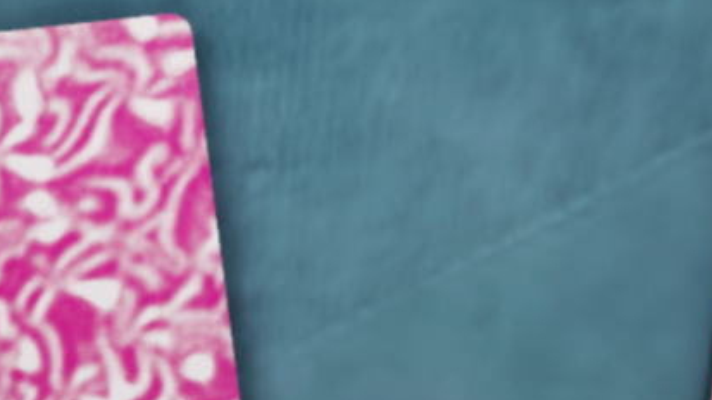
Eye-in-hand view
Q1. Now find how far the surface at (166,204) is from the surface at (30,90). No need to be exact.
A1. 3 centimeters.

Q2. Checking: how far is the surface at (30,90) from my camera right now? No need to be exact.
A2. 17 centimeters.

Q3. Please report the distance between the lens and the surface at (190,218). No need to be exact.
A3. 17 centimeters.

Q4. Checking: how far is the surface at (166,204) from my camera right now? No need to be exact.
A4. 17 centimeters.

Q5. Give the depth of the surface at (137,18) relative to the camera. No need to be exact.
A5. 17 centimeters.

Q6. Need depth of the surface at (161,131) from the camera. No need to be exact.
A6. 17 centimeters.

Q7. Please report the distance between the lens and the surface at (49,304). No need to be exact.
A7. 18 centimeters.

